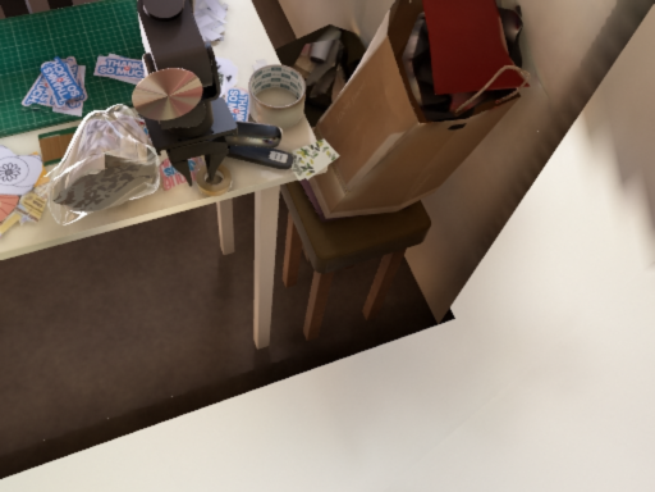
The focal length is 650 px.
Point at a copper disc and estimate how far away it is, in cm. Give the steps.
Position in the image: (177, 85)
Endpoints: (133, 94), (201, 94)
Size in pixels = 201 − 133 = 68 px
True size ≈ 7.1 cm
Depth = focal length × true size ÷ size in pixels = 650 × 7.1 ÷ 68 = 67.9 cm
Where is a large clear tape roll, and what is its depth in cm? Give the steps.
Position in the image: (291, 113)
Endpoints: (248, 96), (305, 96)
Size in pixels = 305 − 248 = 57 px
True size ≈ 8.0 cm
Depth = focal length × true size ÷ size in pixels = 650 × 8.0 ÷ 57 = 91.2 cm
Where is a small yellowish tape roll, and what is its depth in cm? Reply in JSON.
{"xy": [209, 188], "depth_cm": 87.1}
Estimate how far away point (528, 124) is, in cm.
106.3
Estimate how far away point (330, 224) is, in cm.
123.5
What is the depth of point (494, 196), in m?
1.227
